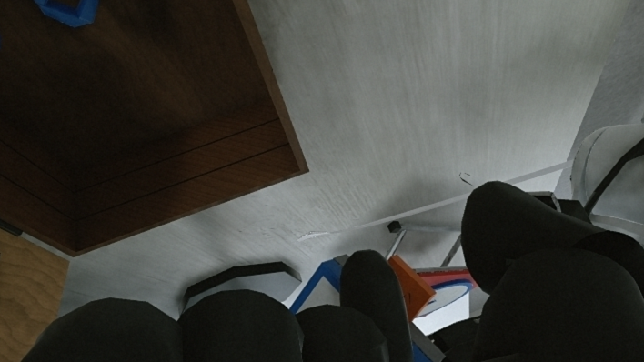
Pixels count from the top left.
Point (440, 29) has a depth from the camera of 11.8 in.
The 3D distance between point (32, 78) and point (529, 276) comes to 9.9 in.
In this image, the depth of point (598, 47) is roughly 14.8 in.
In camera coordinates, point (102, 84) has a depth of 9.6 in.
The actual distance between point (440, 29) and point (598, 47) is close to 6.7 in.
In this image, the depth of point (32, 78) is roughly 9.0 in.
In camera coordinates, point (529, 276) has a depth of 2.6 in.
